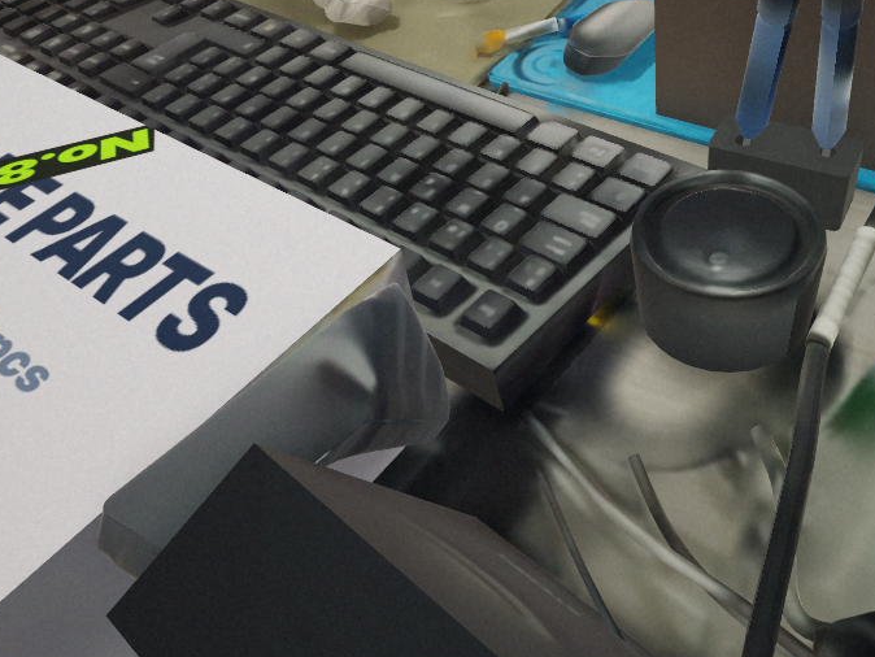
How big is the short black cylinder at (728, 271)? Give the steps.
Actual span: about 7.3 cm
Edges: (728, 170), (728, 372)
Span in pixels = 372 - 170 = 202 px
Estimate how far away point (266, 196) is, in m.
0.26
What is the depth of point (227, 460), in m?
0.19
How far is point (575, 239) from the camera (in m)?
0.32
